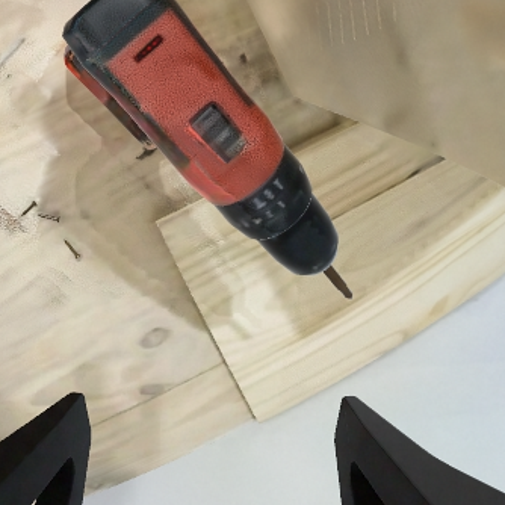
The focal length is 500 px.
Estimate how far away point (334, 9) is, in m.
0.305
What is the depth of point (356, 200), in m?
0.534
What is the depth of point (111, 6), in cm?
19.1
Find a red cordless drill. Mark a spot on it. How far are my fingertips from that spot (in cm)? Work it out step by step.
Where the fingertips would meet: at (212, 419), depth ≈ 10.2 cm
Red cordless drill: at (150, 59), depth ≈ 20.4 cm
Ahead = object depth − fingertip depth = 20.4 − 10.2 = 10.2 cm
Right of the fingertips ≈ -2.8 cm
Down from the fingertips ≈ -10.6 cm
Distance = √(ahead² + right² + down²) = √(10.2² + (-2.8)² + (-10.6)²) = 15.0 cm
